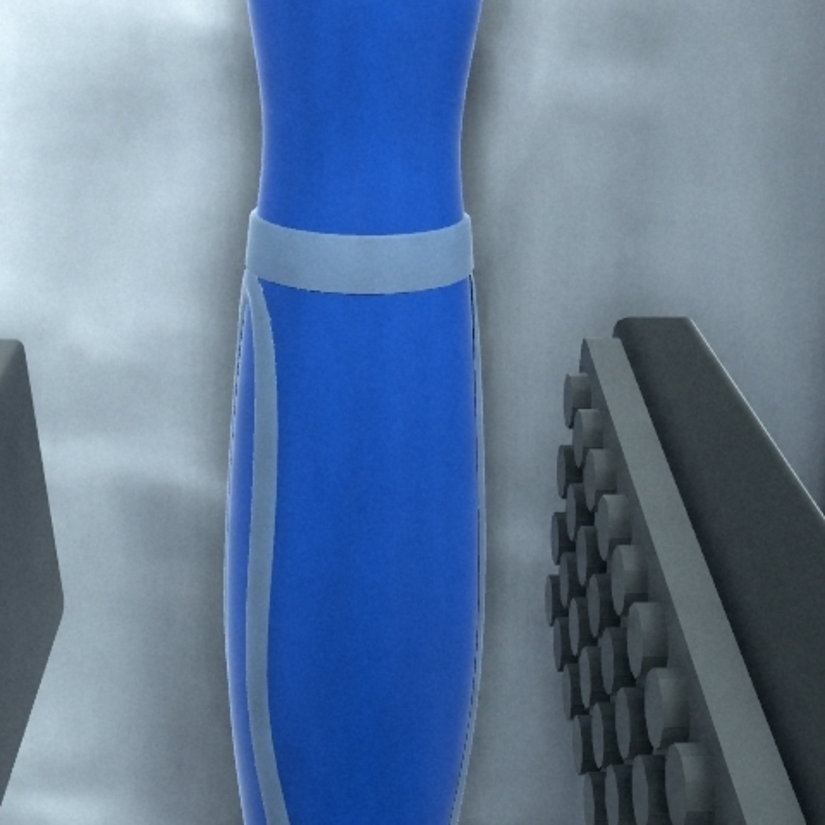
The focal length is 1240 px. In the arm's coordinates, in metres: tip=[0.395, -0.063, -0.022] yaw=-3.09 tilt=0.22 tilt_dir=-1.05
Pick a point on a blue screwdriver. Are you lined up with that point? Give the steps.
Blue screwdriver: at (365, 397)
Spot straight below the gripper: (327, 412)
Gap right in the picture: about 0.002 m
Gap up in the picture: about 0.001 m
Picture right, in the arm's axes = (cos(yaw), sin(yaw)) = (cos(-3.09), sin(-3.09)) = (-0.999, -0.052)
Picture up, in the arm's axes = (-sin(yaw), cos(yaw)) = (0.052, -0.999)
Move = gap right * picture right + gap up * picture up = 0.002 * (-0.999, -0.052) + 0.001 * (0.052, -0.999) = (-0.002, -0.001) m
New position = tip + move = (0.395, -0.063) + (-0.002, -0.001) = (0.393, -0.064) m
Length of the move = sqrt((-0.002)^2 + (-0.001)^2) = 0.002 m
Lined up (within 0.02 m)? 0.002 < 0.02, so yes
